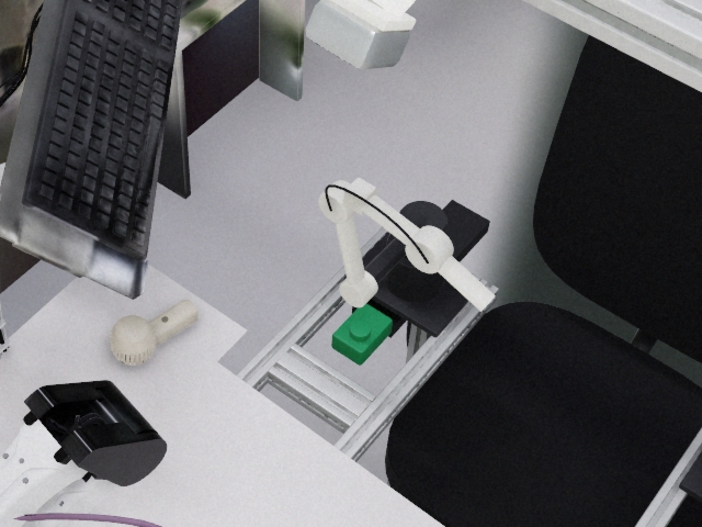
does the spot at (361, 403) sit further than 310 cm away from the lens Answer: No
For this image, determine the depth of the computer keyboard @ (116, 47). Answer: In this image, the depth of the computer keyboard @ (116, 47) is roughly 155 cm.
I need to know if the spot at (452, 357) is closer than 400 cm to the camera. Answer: Yes
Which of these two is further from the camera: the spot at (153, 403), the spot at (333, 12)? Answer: Between the spot at (153, 403) and the spot at (333, 12), the more distant from the lens is the spot at (153, 403).
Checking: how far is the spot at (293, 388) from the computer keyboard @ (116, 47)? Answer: Taking depth into account, the spot at (293, 388) and the computer keyboard @ (116, 47) are 50 cm apart.
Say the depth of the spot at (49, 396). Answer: Relative to the camera, the spot at (49, 396) sits at a depth of 123 cm.
